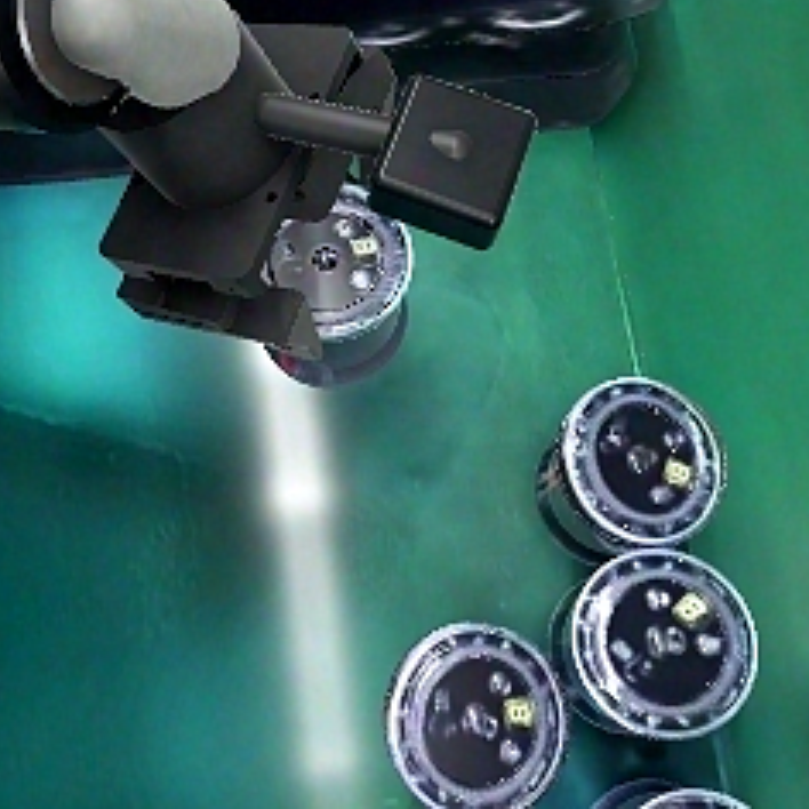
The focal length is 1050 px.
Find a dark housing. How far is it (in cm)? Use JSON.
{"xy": [683, 615], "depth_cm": 41.2}
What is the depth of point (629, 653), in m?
0.408
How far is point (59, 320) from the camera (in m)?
0.533
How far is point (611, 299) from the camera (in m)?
0.536
